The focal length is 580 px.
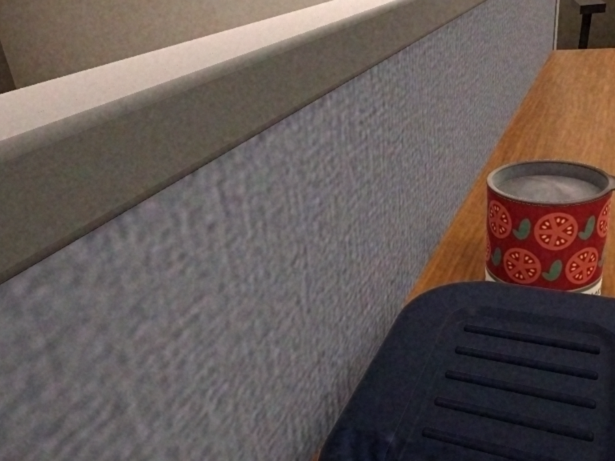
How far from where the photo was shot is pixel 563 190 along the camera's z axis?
31.1 cm

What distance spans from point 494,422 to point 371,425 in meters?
0.043

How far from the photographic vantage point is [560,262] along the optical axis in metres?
0.290

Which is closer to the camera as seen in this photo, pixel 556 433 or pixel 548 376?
pixel 556 433

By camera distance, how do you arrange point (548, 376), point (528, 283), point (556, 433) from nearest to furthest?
point (556, 433) < point (548, 376) < point (528, 283)

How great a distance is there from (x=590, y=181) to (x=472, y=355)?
5.59 inches

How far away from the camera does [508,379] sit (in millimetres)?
220

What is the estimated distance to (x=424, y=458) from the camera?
0.191 m

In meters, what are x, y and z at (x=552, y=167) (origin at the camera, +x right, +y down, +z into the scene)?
(0.141, -0.036, 0.328)

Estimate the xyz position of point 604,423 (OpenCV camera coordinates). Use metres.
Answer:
(0.102, 0.066, 0.195)

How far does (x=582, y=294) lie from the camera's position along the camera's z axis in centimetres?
25.7

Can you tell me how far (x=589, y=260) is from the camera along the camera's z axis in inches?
11.52

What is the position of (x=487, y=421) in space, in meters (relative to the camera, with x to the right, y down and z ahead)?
(0.064, 0.068, 0.202)

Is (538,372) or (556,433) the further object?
(538,372)

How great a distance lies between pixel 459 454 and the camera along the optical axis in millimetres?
191

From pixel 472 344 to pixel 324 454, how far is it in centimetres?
8.4

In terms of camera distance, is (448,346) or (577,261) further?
(577,261)

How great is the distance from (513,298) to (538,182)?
9.4 cm

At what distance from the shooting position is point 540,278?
0.297 meters

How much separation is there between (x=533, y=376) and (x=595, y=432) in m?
0.032

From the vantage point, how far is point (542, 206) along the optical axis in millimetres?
280

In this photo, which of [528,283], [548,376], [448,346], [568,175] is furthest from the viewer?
[568,175]

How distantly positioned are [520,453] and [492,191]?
0.150 meters
